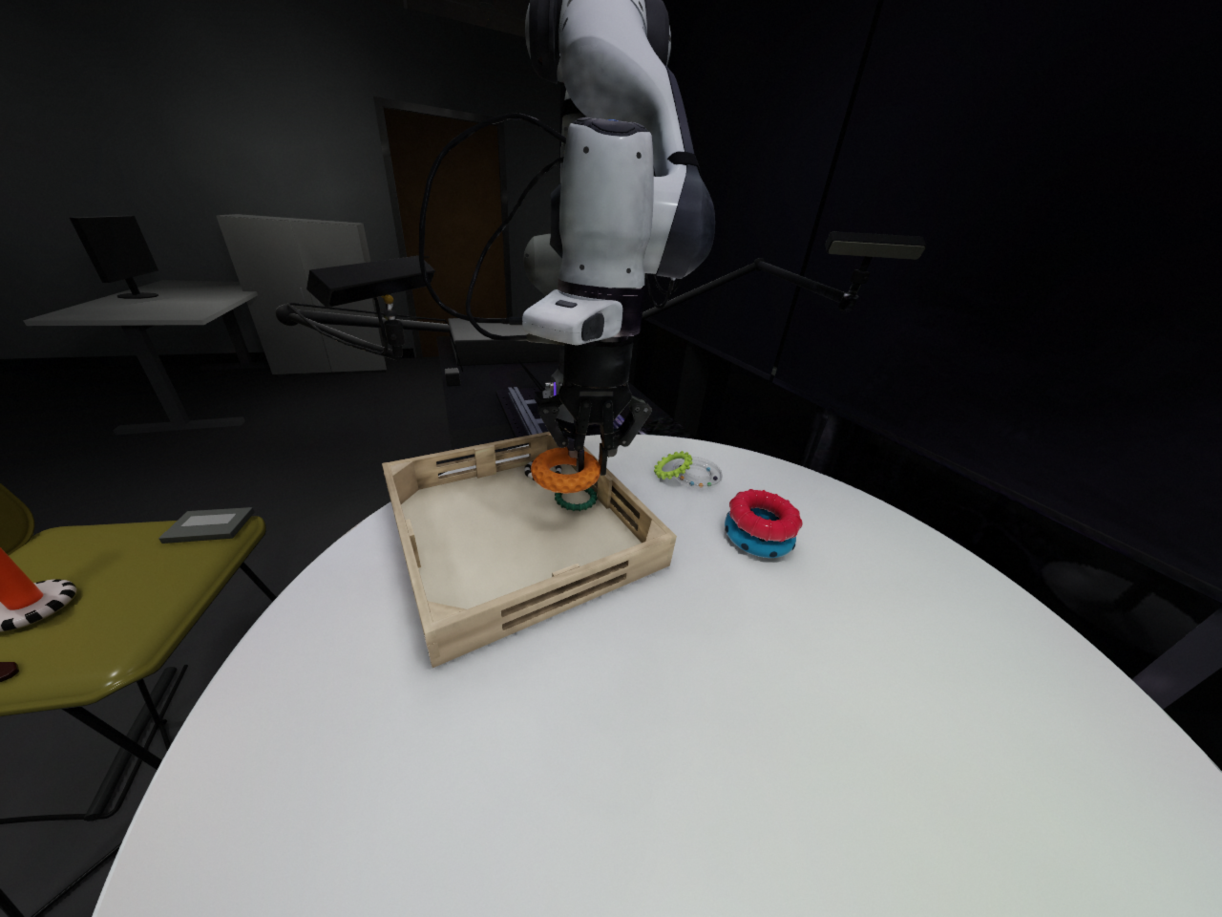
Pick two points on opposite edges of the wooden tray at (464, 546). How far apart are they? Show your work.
Real span ~ 28.4 cm
Edge pixels: (406, 565), (646, 506)
Span in the image = sqrt((646 - 406)**2 + (565 - 506)**2) = 247 px
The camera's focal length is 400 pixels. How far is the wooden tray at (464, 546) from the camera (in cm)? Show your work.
Distance = focal length * real span / span in the image = 400 * 28.4 / 247 = 46.0 cm
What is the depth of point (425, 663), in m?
0.381
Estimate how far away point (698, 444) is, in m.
0.804
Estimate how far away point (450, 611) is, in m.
0.370
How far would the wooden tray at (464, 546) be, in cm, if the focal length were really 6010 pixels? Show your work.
Distance = focal length * real span / span in the image = 6010 * 28.4 / 247 = 691.0 cm
